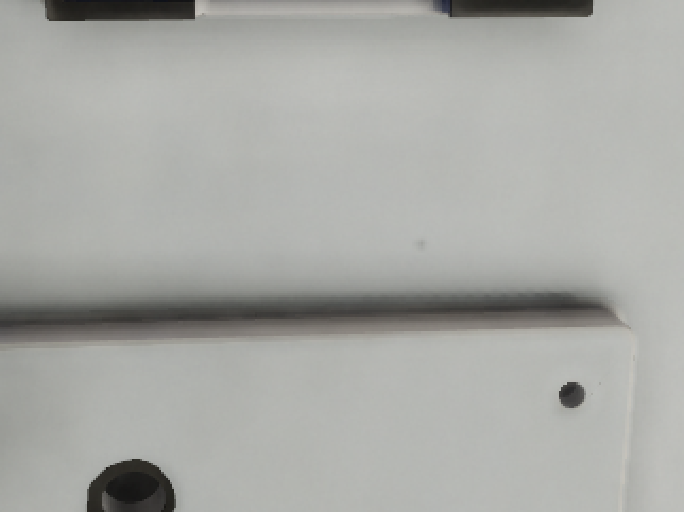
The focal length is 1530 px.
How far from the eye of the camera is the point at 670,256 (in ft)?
0.726

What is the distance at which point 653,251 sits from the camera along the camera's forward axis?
221mm

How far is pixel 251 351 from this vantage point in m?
0.206

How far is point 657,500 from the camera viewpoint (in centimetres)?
23.2

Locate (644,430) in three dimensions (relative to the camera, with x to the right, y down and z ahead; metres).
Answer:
(0.044, 0.026, 0.228)

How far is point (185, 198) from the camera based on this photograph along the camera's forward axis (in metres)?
0.207

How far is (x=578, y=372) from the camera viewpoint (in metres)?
0.215

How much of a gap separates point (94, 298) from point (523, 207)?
2.40 inches

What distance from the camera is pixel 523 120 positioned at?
8.36 inches

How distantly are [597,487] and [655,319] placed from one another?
0.084ft

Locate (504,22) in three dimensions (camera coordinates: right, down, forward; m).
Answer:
(0.022, -0.031, 0.208)

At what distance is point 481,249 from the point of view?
21.6 centimetres

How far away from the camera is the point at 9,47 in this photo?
19.8 centimetres

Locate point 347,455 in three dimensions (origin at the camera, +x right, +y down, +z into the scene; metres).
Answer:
(0.001, 0.028, 0.212)
